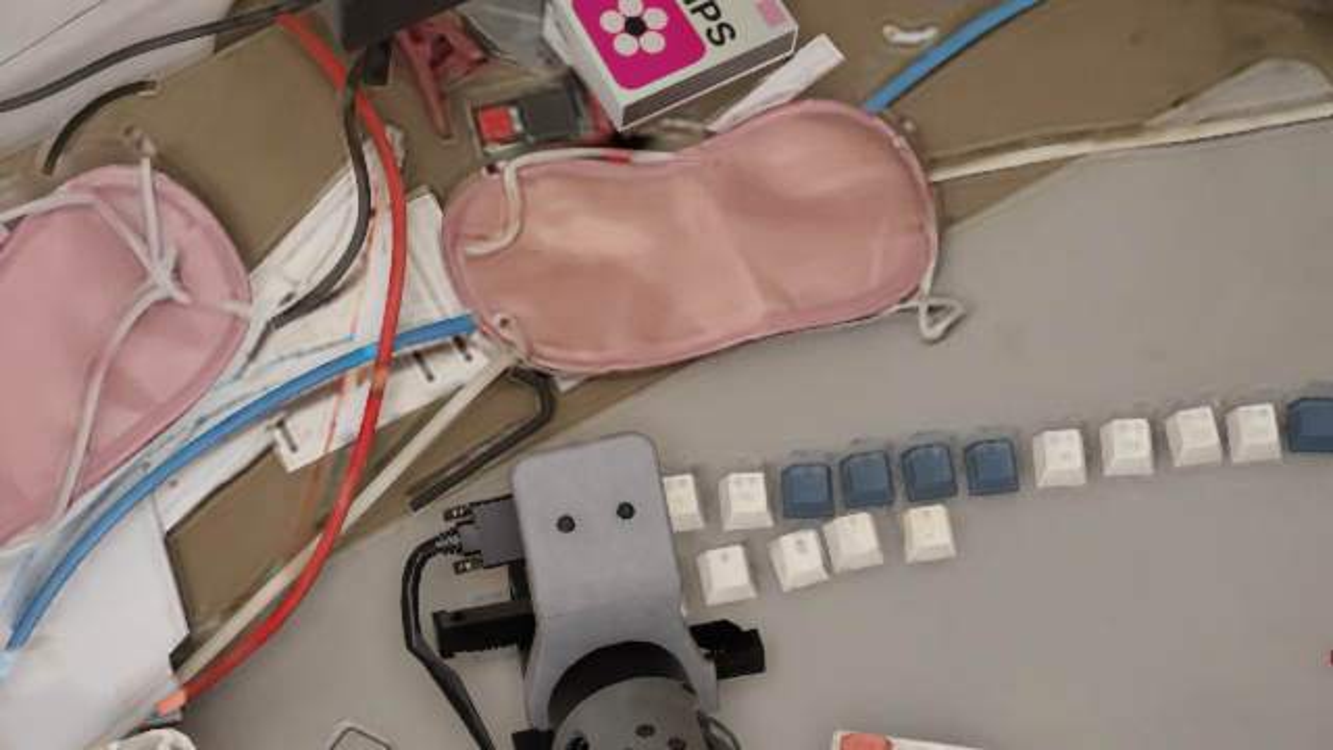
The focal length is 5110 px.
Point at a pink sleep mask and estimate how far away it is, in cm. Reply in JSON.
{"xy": [625, 251], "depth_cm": 183.1}
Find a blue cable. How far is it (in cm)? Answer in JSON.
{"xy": [371, 351], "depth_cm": 181.5}
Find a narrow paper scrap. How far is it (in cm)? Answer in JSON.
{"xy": [825, 55], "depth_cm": 186.6}
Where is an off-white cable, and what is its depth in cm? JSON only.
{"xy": [128, 719], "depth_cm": 177.1}
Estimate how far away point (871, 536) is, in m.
1.80
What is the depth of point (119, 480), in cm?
180.4
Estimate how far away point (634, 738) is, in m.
1.63
